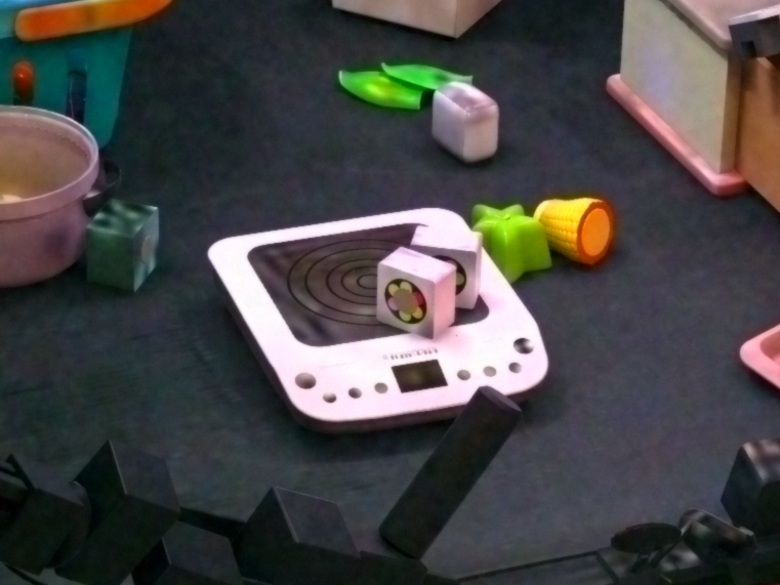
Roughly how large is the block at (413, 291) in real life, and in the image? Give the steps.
Real span: about 4.5 cm
Edges: (377, 279), (454, 306)
Span in pixels = sqrt((454 - 377)^2 + (306 - 279)^2) = 82 px
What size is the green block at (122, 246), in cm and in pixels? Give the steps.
Real span: about 5.2 cm
Edges: (122, 201), (122, 288)
Span in pixels = 288 - 201 = 87 px
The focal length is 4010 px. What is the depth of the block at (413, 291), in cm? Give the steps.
Distance from the camera = focal length * real span / span in pixels = 4010 * 4.5 / 82 = 220.1 cm
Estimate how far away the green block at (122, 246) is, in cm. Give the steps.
Distance from the camera = focal length * real span / span in pixels = 4010 * 5.2 / 87 = 239.7 cm
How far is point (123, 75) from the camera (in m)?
2.52
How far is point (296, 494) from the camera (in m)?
1.75
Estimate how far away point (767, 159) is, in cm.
238.5
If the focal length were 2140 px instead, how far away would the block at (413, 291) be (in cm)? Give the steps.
Distance from the camera = focal length * real span / span in pixels = 2140 * 4.5 / 82 = 117.4 cm
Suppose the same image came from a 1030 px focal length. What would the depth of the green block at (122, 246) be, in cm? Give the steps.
Distance from the camera = focal length * real span / span in pixels = 1030 * 5.2 / 87 = 61.6 cm
